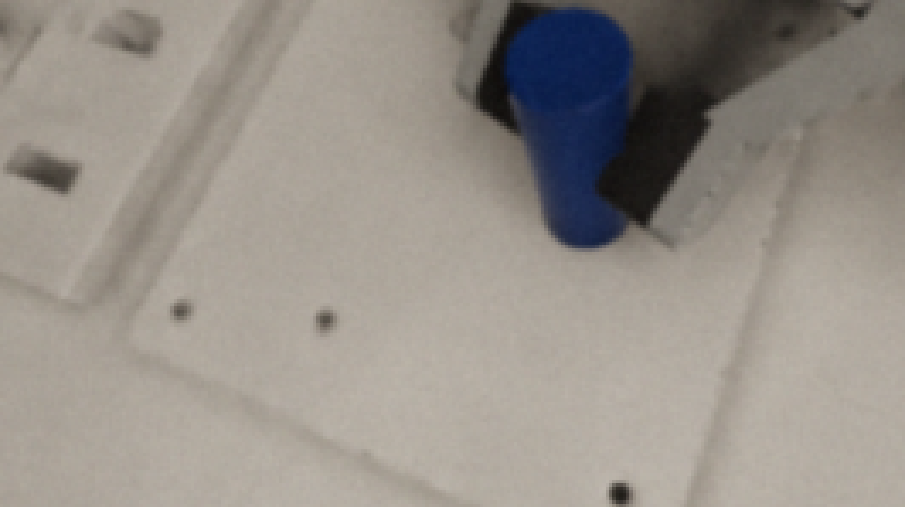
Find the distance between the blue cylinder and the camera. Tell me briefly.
I'd say 2.8 inches.
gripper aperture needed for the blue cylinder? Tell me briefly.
I'd say 0.5 inches.
